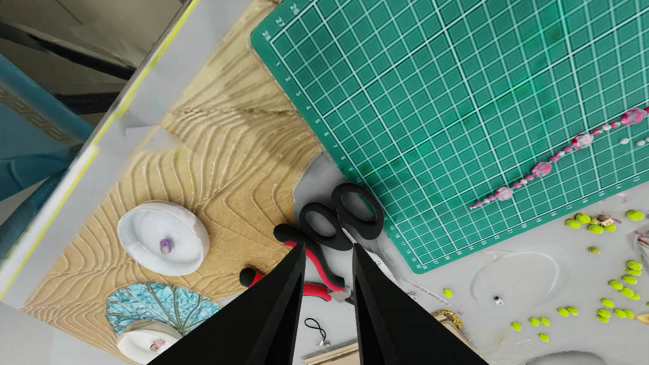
Question: distance the black handled scissors at (365, 230) and the shallow white container at (139, 229)
Measure in centimetres. No need to be exact.
Answer: 19 cm

Question: The flat cardboard at (315, 359) further away than the pink beaded chain at (578, 140)?
Answer: Yes

Question: Give me the depth of the black handled scissors at (365, 230). Measure in centimetres. No need to be exact.
Answer: 17 cm

Question: Range to the spot at pixel (374, 183) in centimetres? No need to be exact.
Answer: 16 cm

Question: how far away is the shallow white container at (139, 229) from the camera in this shot
Measure in centimetres. No need to be exact.
Answer: 18 cm

Question: Need depth of the spot at pixel (302, 282) from the camera. Measure in centimetres. No need to be exact.
Answer: 10 cm

Question: what is distance of the spot at pixel (329, 120) to the camera
Measure in centimetres. No need to be exact.
Answer: 14 cm

